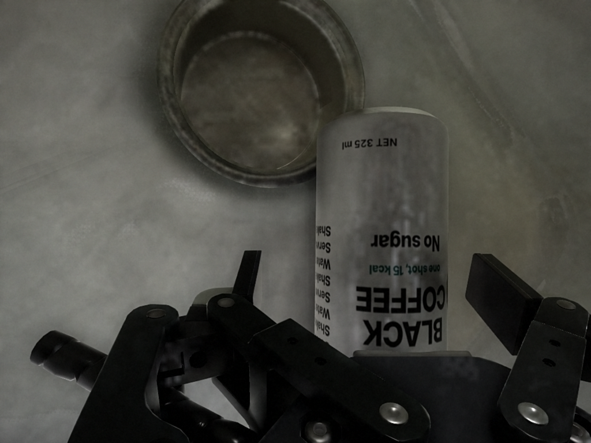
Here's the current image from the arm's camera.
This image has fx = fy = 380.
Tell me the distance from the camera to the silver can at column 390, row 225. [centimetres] 14.3 cm.
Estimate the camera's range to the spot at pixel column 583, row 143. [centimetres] 20.0 cm.
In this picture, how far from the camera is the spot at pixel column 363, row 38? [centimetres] 20.0 cm.
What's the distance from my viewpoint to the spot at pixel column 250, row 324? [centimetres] 9.9 cm.
